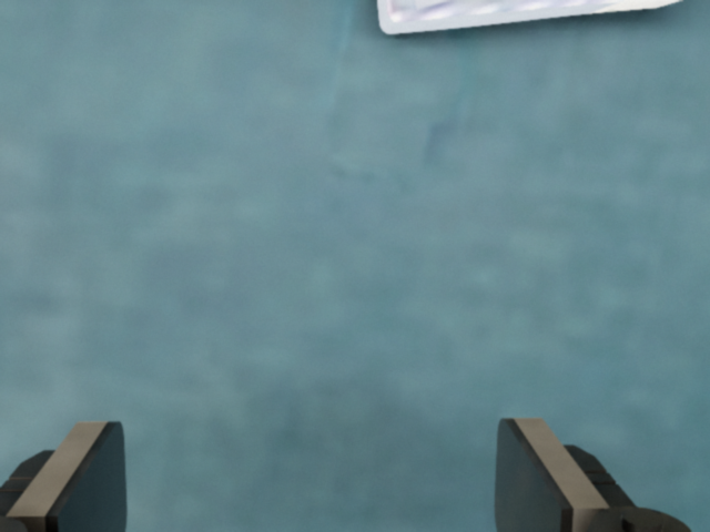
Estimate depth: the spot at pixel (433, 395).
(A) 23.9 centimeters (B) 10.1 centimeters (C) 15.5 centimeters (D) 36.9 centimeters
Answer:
(A) 23.9 centimeters
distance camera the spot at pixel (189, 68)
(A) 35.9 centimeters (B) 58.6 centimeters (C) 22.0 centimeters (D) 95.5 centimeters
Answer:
(C) 22.0 centimeters
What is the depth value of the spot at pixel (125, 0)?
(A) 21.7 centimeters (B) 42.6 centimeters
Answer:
(A) 21.7 centimeters
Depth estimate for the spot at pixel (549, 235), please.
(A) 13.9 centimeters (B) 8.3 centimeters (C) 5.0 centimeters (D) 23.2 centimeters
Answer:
(D) 23.2 centimeters
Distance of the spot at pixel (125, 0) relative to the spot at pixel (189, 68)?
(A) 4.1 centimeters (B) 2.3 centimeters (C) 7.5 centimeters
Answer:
(B) 2.3 centimeters
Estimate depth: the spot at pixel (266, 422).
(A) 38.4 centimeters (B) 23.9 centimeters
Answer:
(B) 23.9 centimeters
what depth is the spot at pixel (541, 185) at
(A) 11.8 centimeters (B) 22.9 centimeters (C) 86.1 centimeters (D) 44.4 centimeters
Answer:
(B) 22.9 centimeters
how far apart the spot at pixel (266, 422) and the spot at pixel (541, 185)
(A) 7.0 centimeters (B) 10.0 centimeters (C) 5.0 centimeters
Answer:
(B) 10.0 centimeters
